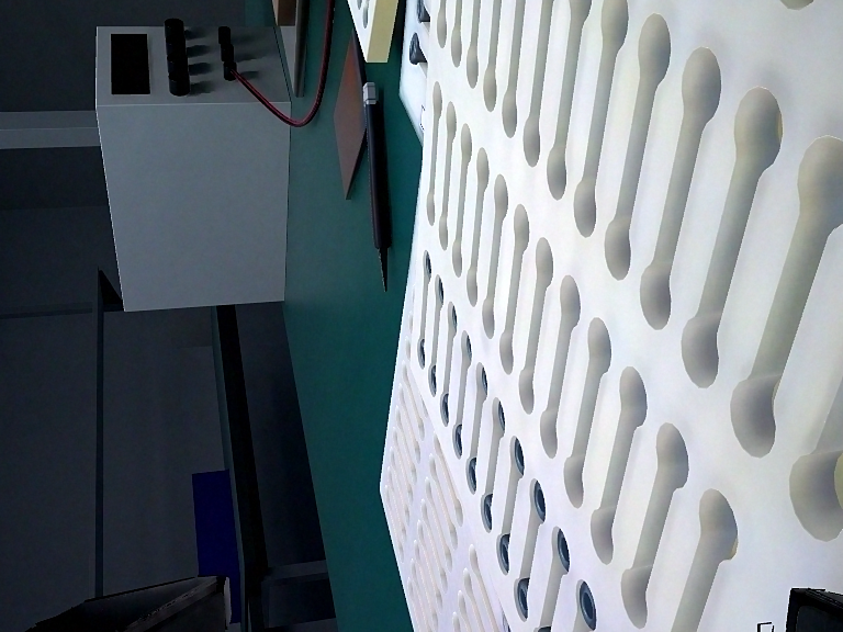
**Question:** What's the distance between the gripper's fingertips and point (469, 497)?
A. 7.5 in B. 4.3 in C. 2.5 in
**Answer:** A. 7.5 in

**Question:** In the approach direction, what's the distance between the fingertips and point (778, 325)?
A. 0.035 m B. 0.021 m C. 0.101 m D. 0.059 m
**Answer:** A. 0.035 m

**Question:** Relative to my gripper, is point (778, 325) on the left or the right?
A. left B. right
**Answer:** B. right

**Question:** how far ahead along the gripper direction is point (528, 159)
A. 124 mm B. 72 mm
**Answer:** A. 124 mm

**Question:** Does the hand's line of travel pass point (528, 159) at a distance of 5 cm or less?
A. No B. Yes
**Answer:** B. Yes

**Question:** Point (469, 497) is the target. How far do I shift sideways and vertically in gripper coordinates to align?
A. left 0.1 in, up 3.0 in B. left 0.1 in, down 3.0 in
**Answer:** B. left 0.1 in, down 3.0 in

